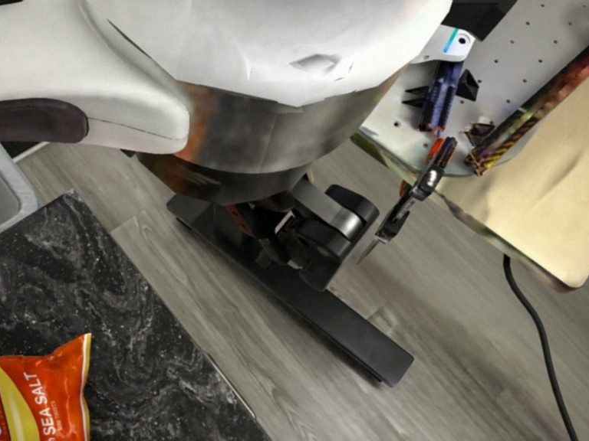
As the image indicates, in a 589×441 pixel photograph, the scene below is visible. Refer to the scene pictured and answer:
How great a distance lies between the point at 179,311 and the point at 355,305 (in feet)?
1.374

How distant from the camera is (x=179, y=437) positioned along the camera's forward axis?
1.864 ft

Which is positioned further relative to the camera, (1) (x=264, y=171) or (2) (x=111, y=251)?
(2) (x=111, y=251)

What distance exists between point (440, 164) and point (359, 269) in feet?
3.137

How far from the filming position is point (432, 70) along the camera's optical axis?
2.429ft

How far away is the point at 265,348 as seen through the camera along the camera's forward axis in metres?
1.478

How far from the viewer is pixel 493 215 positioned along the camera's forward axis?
687 mm

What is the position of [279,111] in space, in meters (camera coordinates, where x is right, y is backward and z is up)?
(-0.003, -0.134, 0.023)

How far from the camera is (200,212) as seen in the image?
4.908 ft

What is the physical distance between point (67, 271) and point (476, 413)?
1150mm

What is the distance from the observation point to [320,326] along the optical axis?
142.7 cm

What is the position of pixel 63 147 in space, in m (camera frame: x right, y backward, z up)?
(-0.587, -1.613, 0.186)

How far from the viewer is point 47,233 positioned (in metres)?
0.627

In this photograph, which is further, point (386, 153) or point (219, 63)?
point (386, 153)

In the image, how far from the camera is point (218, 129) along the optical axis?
0.475 ft

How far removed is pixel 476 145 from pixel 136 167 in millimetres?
1117

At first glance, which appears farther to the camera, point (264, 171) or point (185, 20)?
point (264, 171)
